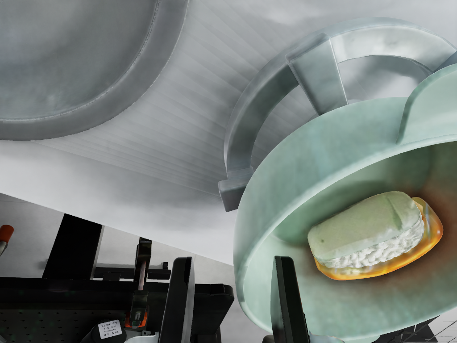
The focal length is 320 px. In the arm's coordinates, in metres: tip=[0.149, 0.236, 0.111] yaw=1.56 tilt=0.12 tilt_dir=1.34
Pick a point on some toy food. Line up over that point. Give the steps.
Toy food: at (363, 237)
Spot straight below the gripper: (216, 157)
Gap right in the image ≈ 0.063 m
Gap up in the image ≈ -0.011 m
Image right, in the arm's axes = (cos(yaw), sin(yaw)) = (cos(1.56), sin(1.56)) = (0.011, 1.000)
Image up, in the arm's axes = (-sin(yaw), cos(yaw)) = (-1.000, 0.011)
Move = gap right * image right + gap up * image up = 0.063 * (0.011, 1.000) + (-0.011) * (-1.000, 0.011) = (0.012, 0.063) m
New position = tip + move = (0.149, 0.236) + (0.012, 0.063) = (0.161, 0.299) m
Length of the move = sqrt(0.012^2 + 0.063^2) = 0.064 m
Lined up before the move (within 0.02 m)? 0.064 >= 0.02, so no
